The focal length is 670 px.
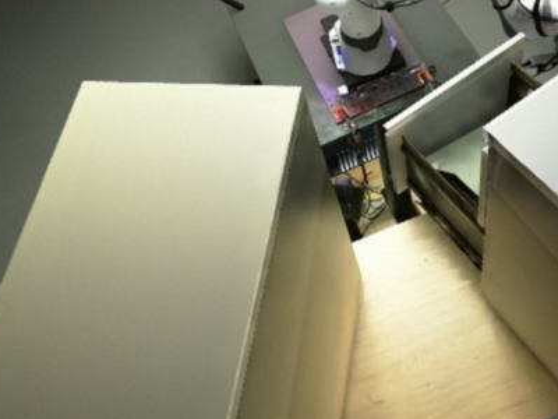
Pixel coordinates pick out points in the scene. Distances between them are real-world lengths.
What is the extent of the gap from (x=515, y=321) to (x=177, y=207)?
0.872m

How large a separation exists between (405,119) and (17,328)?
2.938 feet

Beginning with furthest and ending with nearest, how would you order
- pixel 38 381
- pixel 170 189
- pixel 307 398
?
pixel 307 398, pixel 170 189, pixel 38 381

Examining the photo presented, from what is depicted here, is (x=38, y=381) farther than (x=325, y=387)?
No

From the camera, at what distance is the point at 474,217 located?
4.564 ft

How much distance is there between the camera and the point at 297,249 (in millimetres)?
1045

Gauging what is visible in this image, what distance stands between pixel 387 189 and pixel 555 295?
129.6 centimetres

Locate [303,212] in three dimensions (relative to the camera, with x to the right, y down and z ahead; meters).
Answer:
(0.038, 0.005, 1.061)

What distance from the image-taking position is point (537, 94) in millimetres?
1006

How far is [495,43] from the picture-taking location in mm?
2960

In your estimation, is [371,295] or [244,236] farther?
[371,295]

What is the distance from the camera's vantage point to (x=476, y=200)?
1.553m

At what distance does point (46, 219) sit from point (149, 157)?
0.178 m

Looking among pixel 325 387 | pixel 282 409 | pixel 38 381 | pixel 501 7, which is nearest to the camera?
pixel 38 381

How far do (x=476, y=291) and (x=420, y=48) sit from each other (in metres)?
0.768

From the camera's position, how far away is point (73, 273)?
93.8 centimetres

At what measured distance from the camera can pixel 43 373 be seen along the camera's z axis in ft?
2.882

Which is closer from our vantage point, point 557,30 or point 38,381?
point 38,381

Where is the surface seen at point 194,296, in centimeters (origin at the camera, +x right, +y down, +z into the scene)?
(-11.0, 11.3, 87.9)

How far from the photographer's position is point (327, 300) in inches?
50.59

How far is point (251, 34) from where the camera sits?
7.022 ft

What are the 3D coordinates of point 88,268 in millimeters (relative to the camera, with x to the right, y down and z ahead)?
(-266, 82, 935)

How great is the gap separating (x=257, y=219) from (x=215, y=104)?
217 mm
